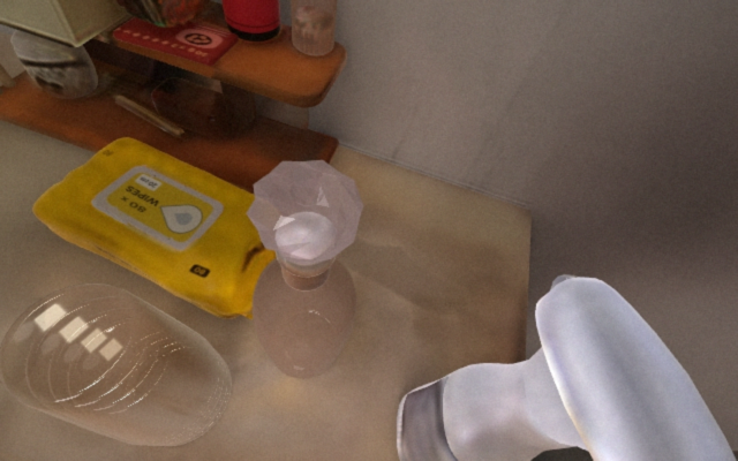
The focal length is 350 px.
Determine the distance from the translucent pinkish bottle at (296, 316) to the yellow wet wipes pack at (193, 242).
158 mm
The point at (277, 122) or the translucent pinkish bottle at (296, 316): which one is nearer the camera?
the translucent pinkish bottle at (296, 316)
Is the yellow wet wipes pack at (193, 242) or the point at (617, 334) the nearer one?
the point at (617, 334)
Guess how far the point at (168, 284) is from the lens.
294 mm
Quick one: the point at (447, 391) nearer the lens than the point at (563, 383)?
no
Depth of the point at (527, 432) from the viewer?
143 mm
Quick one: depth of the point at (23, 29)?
294 mm
